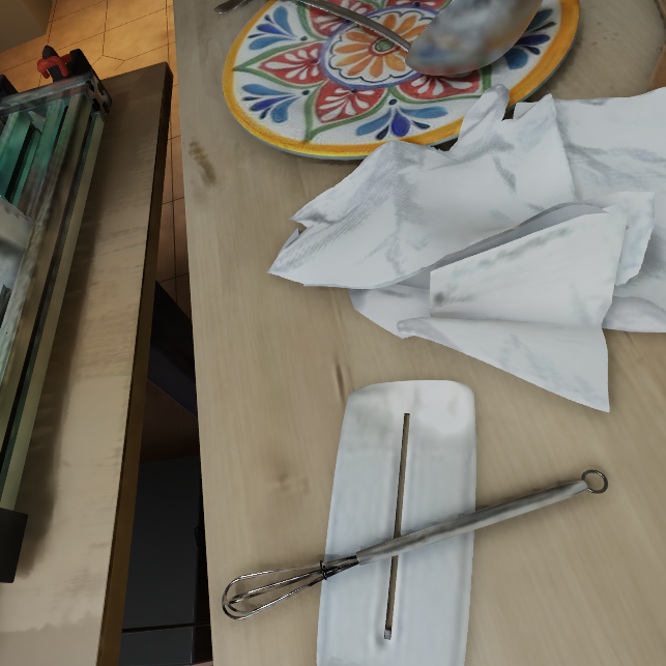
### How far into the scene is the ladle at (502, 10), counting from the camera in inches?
11.3

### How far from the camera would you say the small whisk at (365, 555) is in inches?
8.4

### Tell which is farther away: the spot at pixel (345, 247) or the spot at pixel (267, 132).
spot at pixel (267, 132)

